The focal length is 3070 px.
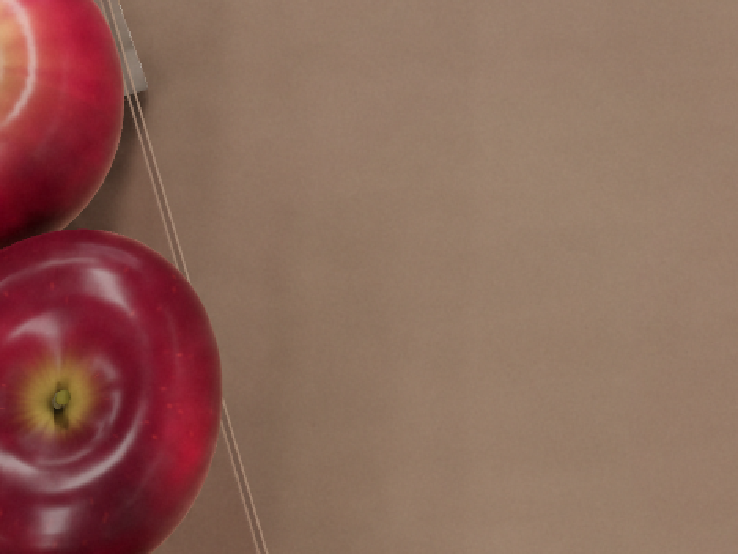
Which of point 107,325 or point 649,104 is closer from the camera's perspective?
point 107,325

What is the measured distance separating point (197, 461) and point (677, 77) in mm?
332

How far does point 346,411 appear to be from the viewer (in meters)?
0.976

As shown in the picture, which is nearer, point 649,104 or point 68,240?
point 68,240

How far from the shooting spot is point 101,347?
0.708 meters

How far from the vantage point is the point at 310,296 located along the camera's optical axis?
98.4 centimetres

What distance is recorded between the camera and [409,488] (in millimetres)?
970

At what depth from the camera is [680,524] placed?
96.5 centimetres

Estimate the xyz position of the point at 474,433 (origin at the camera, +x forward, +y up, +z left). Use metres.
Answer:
(0.973, -0.050, -0.033)

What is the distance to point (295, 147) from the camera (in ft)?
3.264

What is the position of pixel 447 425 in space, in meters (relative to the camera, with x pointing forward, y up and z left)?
(0.974, -0.047, -0.025)

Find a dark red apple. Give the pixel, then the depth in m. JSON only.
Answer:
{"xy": [47, 383], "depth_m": 0.714}

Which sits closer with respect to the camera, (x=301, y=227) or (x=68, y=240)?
(x=68, y=240)

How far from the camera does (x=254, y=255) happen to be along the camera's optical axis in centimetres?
98.7

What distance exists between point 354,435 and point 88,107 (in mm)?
264

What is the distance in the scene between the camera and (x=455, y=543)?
96.6 cm

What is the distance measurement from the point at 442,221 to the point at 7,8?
0.283 m

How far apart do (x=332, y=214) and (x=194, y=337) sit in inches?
11.02
